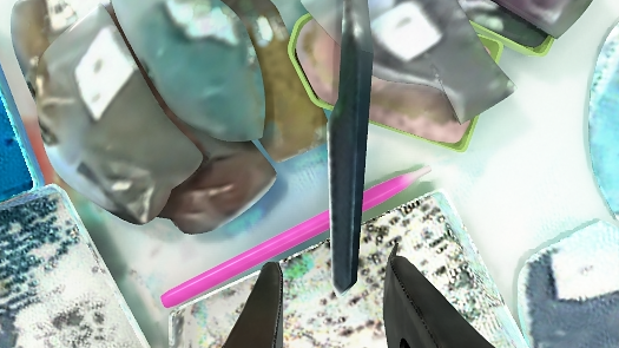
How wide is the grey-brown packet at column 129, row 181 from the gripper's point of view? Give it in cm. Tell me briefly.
Roughly 4.9 cm.
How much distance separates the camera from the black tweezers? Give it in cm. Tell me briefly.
15.4 cm, roughly.
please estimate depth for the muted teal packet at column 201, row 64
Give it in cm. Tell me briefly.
The muted teal packet at column 201, row 64 sits about 15.9 cm away.
